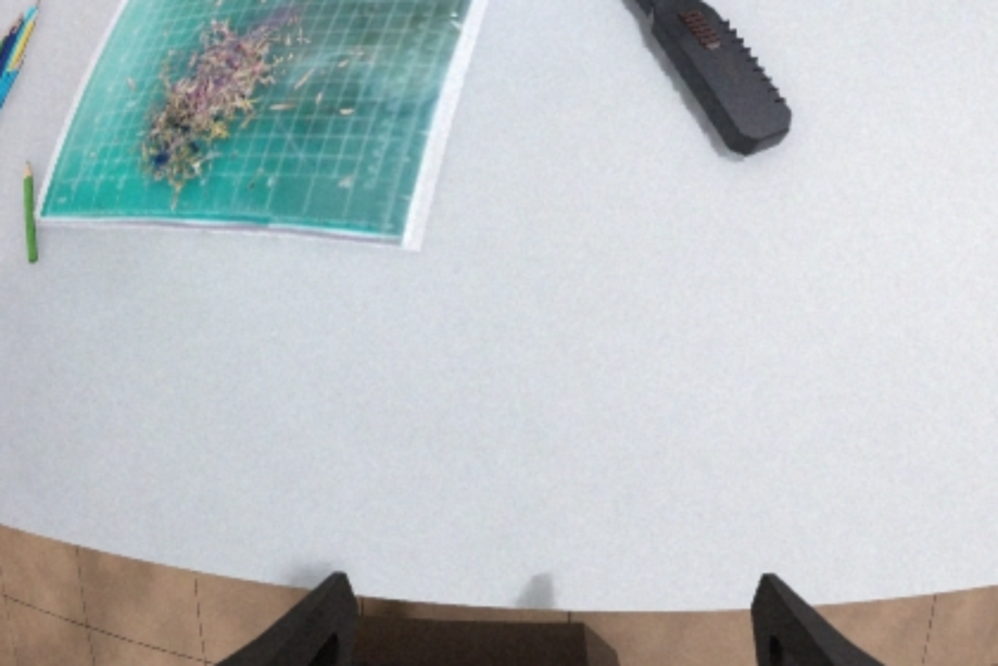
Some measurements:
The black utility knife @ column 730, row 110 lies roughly 24.6 centimetres from the fingertips.
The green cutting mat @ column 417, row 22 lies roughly 31.4 centimetres from the fingertips.
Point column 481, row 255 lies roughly 19.0 centimetres from the fingertips.
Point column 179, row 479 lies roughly 25.7 centimetres from the fingertips.
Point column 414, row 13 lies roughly 32.2 centimetres from the fingertips.
